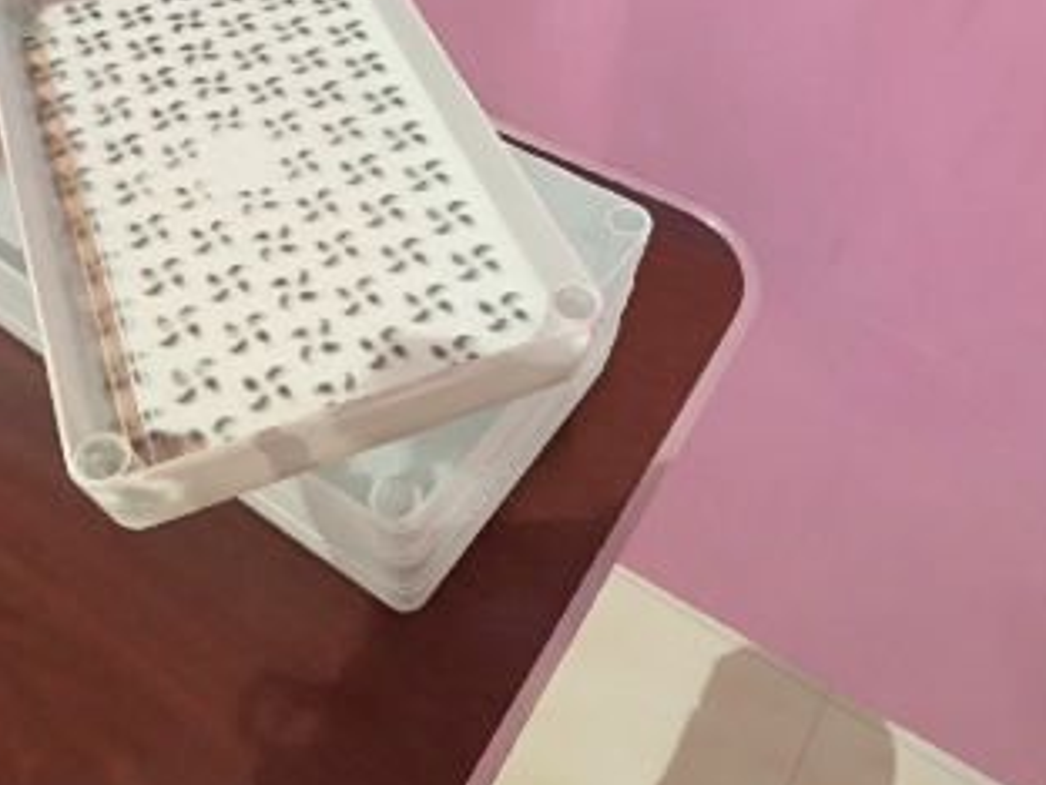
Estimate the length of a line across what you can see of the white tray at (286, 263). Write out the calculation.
Physical span ~ 19.1 cm
Edges: (23, 245), (505, 145)
Apparent span = sqrt((505 - 23)**2 + (245 - 145)**2) = 492 px
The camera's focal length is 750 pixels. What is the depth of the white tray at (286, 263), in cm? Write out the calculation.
Distance = focal length * physical span / apparent span = 750 * 19.1 / 492 = 29.1 cm
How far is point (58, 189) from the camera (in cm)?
32.4
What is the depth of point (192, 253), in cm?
30.6
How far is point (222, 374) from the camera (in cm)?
27.9
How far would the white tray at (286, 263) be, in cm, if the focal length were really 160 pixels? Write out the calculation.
Distance = focal length * physical span / apparent span = 160 * 19.1 / 492 = 6.2 cm
